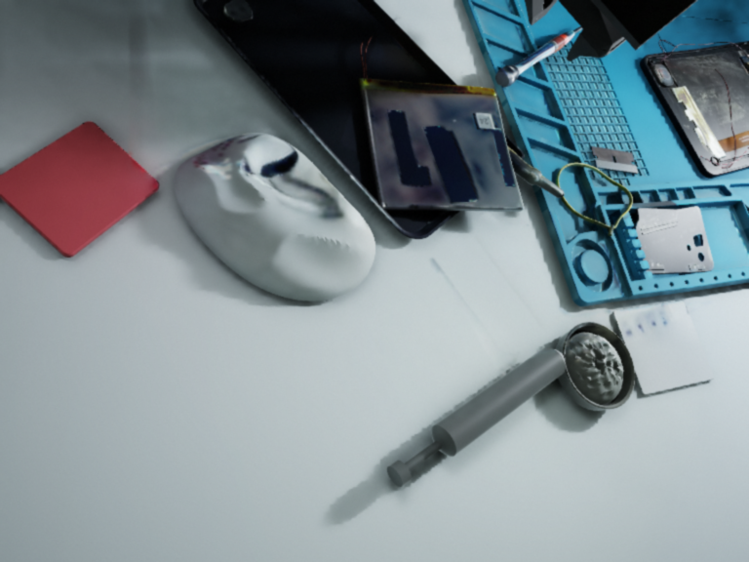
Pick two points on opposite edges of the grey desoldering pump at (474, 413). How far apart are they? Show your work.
Actual size ≈ 1.9 cm
Endpoints: (466, 402), (486, 431)
Apparent size = sqrt((486 - 466)^2 + (431 - 402)^2) = 35 px
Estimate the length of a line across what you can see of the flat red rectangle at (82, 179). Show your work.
Actual size ≈ 6.3 cm
Endpoints: (27, 223), (122, 149)
Apparent size = sqrt((122 - 27)^2 + (223 - 149)^2) = 120 px
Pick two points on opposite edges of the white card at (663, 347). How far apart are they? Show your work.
Actual size ≈ 5.7 cm
Endpoints: (648, 305), (678, 387)
Apparent size = sqrt((678 - 648)^2 + (387 - 305)^2) = 87 px
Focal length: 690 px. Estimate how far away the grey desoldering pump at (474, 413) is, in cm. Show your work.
Depth = focal length * actual size / apparent size = 690 * 1.9 / 35 = 37.5 cm
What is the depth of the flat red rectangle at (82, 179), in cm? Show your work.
Depth = focal length * actual size / apparent size = 690 * 6.3 / 120 = 36.2 cm
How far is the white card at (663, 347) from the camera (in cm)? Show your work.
Depth = focal length * actual size / apparent size = 690 * 5.7 / 87 = 45.2 cm
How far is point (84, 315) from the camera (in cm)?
33.0
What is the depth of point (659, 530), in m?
0.409
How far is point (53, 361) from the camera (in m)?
0.317
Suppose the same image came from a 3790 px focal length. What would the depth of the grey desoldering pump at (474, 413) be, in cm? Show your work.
Depth = focal length * actual size / apparent size = 3790 * 1.9 / 35 = 205.7 cm
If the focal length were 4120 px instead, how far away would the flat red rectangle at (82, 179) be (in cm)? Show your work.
Depth = focal length * actual size / apparent size = 4120 * 6.3 / 120 = 216.3 cm
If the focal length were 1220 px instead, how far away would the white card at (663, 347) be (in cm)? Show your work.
Depth = focal length * actual size / apparent size = 1220 * 5.7 / 87 = 79.9 cm
